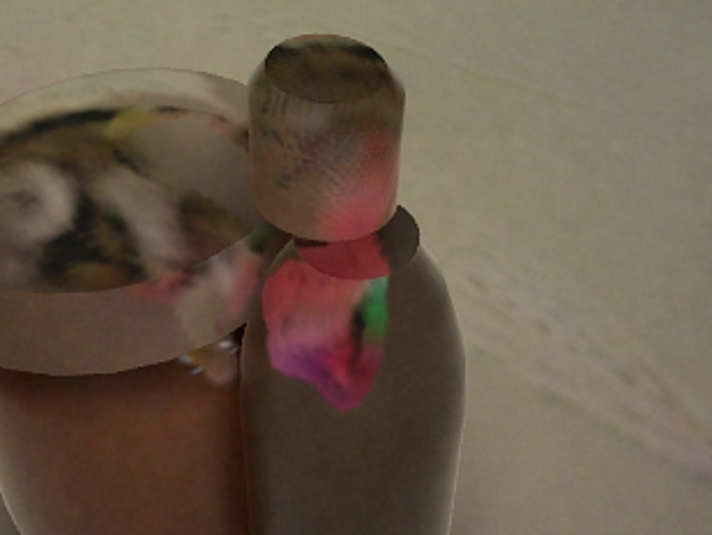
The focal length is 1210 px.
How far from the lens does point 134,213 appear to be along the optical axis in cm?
19.2

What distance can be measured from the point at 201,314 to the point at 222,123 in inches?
1.57

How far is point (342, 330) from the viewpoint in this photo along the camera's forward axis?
182mm

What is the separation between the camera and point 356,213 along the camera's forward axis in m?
0.174

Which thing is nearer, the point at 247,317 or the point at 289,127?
the point at 289,127

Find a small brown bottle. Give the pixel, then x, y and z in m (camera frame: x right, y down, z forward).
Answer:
(335, 471), at (-0.003, 0.033, 0.196)

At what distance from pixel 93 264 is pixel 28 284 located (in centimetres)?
1.0

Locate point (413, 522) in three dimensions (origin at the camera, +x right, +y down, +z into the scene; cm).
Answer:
(1.0, 4.5, 21.2)

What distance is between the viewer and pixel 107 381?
19.7 cm

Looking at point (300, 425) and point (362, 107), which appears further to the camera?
point (300, 425)

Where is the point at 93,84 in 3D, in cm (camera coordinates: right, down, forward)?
(-4.8, -3.3, 21.9)

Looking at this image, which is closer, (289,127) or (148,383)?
(289,127)

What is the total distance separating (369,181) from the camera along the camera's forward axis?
171 mm

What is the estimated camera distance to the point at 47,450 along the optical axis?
20.9 cm

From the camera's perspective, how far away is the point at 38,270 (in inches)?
7.14

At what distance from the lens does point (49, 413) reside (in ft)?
0.659

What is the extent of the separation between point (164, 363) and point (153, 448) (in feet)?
0.055
